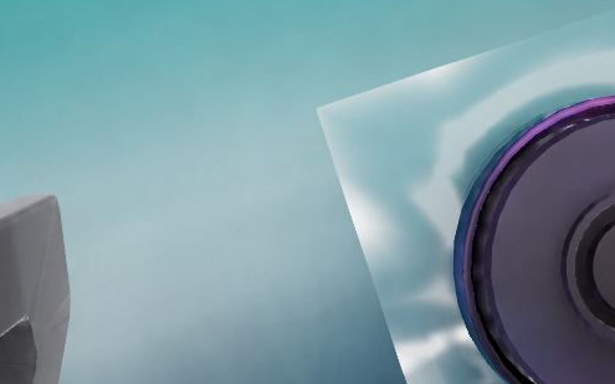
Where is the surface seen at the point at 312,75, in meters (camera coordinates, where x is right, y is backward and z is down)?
(0.001, -0.177, -0.022)

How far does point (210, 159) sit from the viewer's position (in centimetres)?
17.6

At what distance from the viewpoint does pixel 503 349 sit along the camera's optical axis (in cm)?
16.9

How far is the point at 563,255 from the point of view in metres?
0.16

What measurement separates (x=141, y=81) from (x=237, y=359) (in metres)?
0.06

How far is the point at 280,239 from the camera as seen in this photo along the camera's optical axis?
0.18m

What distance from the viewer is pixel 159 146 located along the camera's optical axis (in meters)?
0.17

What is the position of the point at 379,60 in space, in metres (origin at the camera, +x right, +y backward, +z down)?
(0.014, -0.177, -0.025)

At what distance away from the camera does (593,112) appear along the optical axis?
17.5cm

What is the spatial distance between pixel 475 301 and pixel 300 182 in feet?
0.13

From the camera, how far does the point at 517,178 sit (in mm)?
164

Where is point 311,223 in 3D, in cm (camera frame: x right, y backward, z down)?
(0.1, -17.6, 0.6)

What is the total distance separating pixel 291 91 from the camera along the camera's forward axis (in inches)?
6.95

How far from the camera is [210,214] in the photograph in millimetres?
175

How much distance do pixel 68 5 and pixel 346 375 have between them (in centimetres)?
8.8

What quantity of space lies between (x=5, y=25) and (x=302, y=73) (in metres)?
0.06

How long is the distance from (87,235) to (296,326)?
4.3 centimetres
